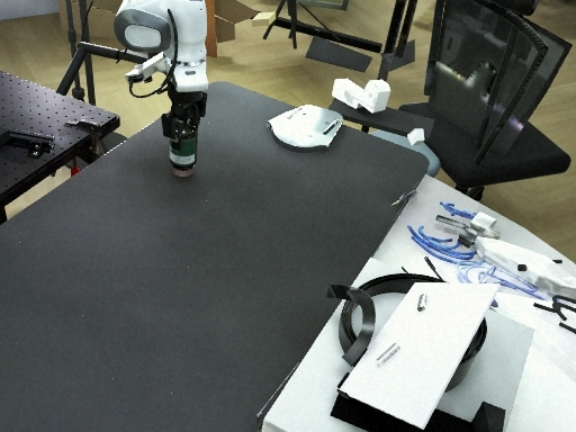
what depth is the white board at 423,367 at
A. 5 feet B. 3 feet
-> B.
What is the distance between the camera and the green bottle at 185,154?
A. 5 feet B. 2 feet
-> A.
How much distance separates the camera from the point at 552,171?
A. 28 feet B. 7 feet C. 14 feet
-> B.
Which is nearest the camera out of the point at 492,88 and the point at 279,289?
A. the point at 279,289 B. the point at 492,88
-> A.
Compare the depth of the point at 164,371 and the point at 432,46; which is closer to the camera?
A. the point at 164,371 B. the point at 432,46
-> A.
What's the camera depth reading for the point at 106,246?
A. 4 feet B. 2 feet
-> A.
